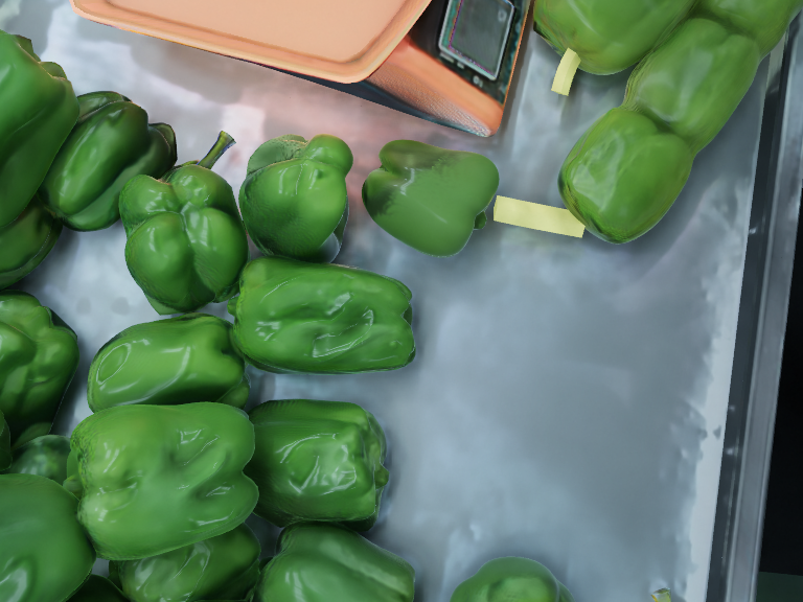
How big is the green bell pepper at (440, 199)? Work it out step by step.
True size ~ 8.2 cm
Opposite edges: (368, 176), (486, 215)
Size in the image = sqrt((486 - 368)**2 + (215 - 176)**2) = 124 px
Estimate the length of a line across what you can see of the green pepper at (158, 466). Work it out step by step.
True size ~ 8.0 cm
Opposite edges: (154, 405), (165, 551)
Size in the image = sqrt((165 - 154)**2 + (551 - 405)**2) = 146 px
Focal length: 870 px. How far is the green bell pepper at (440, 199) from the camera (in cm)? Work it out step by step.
Distance from the camera = focal length * true size / size in the image = 870 * 8.2 / 124 = 57.5 cm
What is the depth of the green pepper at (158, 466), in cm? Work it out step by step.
Distance from the camera = focal length * true size / size in the image = 870 * 8.0 / 146 = 47.7 cm
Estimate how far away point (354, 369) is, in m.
0.56
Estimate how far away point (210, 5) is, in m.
0.53
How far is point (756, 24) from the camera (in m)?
0.58
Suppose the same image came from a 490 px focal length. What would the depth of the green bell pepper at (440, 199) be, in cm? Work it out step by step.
Distance from the camera = focal length * true size / size in the image = 490 * 8.2 / 124 = 32.4 cm
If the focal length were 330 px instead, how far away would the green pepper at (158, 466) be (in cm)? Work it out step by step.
Distance from the camera = focal length * true size / size in the image = 330 * 8.0 / 146 = 18.1 cm
